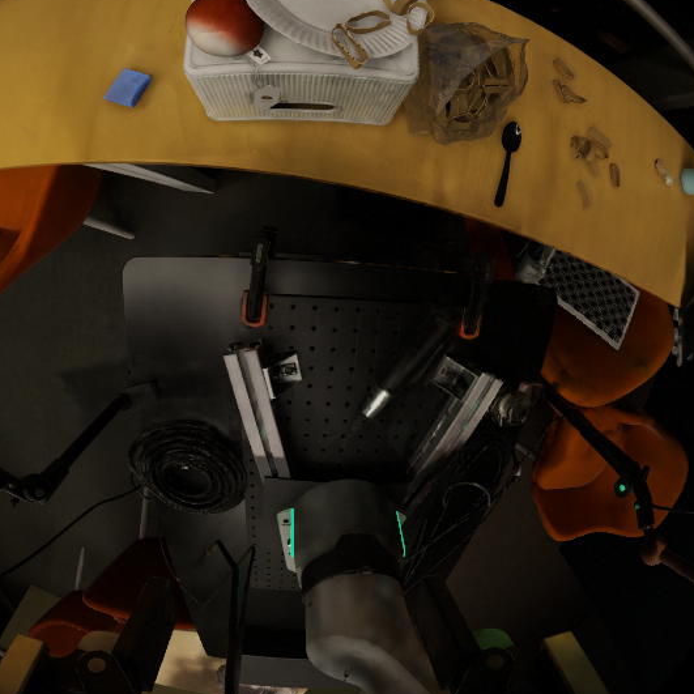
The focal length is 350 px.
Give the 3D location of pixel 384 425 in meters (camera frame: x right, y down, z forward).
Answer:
(0.053, 0.106, 0.469)

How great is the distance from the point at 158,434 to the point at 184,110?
496 mm

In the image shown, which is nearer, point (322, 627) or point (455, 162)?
point (322, 627)

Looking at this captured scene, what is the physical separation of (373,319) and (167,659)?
183.4cm

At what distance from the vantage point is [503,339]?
0.462 metres

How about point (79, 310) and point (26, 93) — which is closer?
point (26, 93)

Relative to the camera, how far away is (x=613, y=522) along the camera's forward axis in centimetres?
110.1

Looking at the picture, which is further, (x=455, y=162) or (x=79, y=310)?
(x=79, y=310)

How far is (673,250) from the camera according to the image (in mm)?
616

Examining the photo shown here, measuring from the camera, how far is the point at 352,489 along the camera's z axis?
42.8 cm

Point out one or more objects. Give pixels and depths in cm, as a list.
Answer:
- rubber band pack (471,93): 34.1 cm

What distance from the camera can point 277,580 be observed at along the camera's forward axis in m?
0.580

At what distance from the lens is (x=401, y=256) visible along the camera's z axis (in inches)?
50.04

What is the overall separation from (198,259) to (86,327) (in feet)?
4.013

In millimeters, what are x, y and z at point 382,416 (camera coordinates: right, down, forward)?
(48, 92, 463)

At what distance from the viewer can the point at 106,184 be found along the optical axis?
1008 millimetres

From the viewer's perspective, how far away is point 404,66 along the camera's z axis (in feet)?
0.991

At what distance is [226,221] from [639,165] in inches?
49.95
